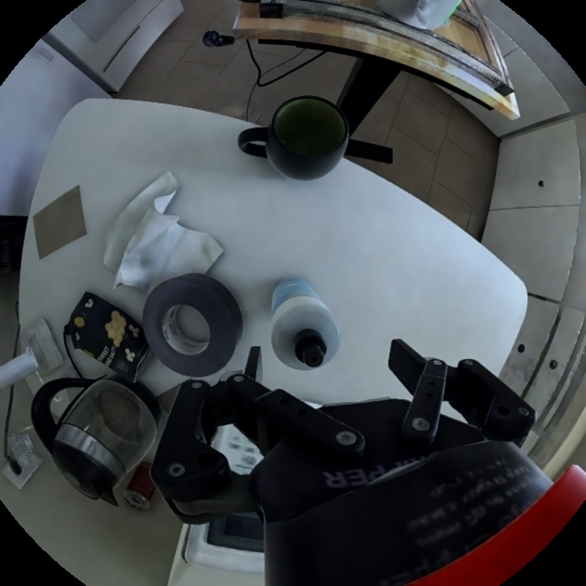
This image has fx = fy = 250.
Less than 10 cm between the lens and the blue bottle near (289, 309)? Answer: no
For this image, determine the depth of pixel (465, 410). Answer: 9.8 cm
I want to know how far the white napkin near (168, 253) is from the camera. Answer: 34.8 cm
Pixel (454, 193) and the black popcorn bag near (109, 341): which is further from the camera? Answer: pixel (454, 193)
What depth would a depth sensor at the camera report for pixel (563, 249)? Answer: 55.0 cm
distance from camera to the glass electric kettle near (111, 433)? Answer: 25.8 cm
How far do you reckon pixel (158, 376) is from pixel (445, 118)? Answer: 176.9 cm
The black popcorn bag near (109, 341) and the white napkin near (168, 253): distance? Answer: 17.8 cm
